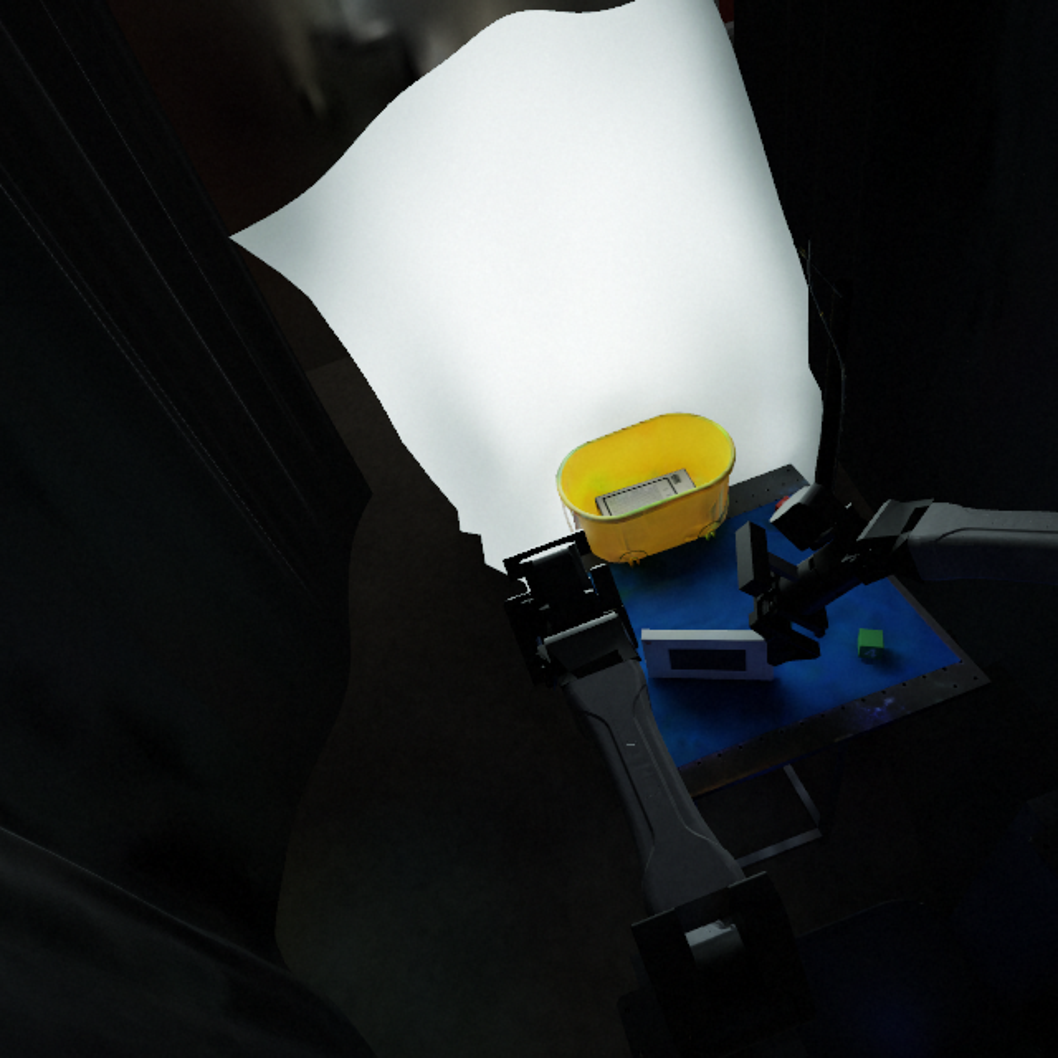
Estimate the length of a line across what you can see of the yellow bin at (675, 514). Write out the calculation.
Physical size ≈ 23.3 cm
Edge pixels: (629, 426), (673, 546)
Size in pixels = √((673 − 629)² + (546 − 426)²) = 128 px
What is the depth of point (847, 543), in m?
0.75
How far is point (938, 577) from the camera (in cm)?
68.0
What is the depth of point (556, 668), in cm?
59.1
